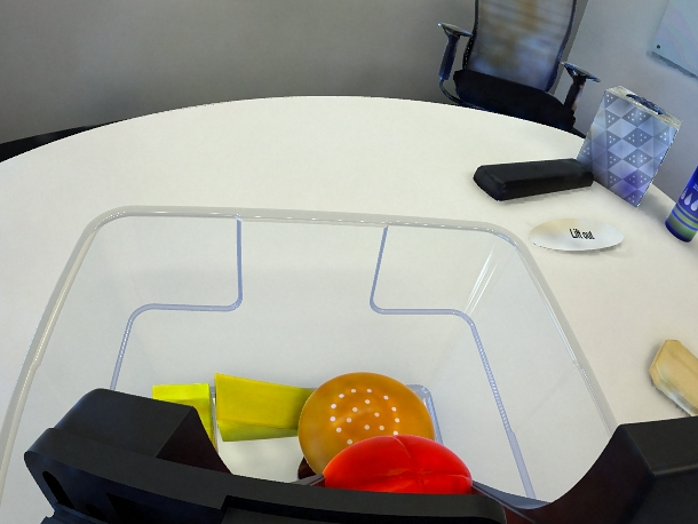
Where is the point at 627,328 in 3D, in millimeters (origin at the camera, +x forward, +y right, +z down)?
(322, 248, 60)

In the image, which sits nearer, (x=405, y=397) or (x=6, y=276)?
(x=405, y=397)

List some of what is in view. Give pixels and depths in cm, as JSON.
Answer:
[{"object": "office chair", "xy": [520, 88], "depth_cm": 162.0}, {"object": "blue spray bottle", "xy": [687, 209], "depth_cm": 44.1}, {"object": "tissue box", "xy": [612, 147], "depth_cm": 49.8}, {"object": "yellow ramp", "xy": [235, 401], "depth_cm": 20.5}, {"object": "black elongated bar", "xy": [531, 182], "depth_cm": 45.1}]

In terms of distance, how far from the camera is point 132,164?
0.402m

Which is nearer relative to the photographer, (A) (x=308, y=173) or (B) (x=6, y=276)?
(B) (x=6, y=276)

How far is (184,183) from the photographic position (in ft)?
1.270

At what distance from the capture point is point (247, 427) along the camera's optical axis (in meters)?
0.202

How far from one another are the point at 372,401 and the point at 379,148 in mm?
351

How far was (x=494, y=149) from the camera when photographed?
549mm

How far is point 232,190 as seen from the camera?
388 mm

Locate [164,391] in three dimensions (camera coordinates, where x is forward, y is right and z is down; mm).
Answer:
(195, -94, 64)

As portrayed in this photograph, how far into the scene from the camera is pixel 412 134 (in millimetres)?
538

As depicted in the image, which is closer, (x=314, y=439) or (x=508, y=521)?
(x=508, y=521)

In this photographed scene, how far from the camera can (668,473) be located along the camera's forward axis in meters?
0.037

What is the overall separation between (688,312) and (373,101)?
509 mm

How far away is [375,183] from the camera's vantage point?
0.431m

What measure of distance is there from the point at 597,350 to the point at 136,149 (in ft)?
1.625

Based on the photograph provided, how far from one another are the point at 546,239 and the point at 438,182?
13.1 centimetres
